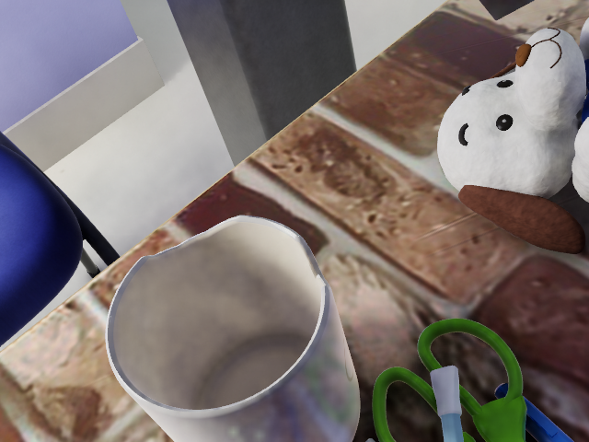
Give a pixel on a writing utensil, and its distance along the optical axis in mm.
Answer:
[449, 420], 246 mm

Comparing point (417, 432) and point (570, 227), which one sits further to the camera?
point (570, 227)

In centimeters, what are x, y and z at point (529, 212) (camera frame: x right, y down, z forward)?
(10.3, -0.4, 29.8)

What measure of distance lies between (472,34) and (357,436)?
0.262m

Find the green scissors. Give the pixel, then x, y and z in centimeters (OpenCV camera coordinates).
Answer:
[499,426], at (7.6, 7.7, 25.3)

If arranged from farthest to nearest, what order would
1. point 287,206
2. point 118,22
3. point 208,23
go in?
point 118,22, point 208,23, point 287,206

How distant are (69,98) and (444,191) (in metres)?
1.391

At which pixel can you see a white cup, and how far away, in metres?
(209, 321), 0.286 metres

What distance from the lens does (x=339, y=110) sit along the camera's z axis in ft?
1.319

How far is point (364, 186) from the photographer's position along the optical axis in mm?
361

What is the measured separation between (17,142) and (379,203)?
4.516ft

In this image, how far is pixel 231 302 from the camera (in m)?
0.285

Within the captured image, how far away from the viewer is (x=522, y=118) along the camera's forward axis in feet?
0.966

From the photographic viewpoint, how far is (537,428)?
257 millimetres

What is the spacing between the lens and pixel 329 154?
0.381m

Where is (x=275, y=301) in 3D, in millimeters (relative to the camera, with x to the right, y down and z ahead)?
(-8, 34, 286)

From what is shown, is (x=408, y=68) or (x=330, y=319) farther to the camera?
(x=408, y=68)

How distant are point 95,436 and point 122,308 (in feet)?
0.321

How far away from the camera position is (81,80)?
5.172 feet

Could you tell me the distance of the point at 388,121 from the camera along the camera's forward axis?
15.27 inches
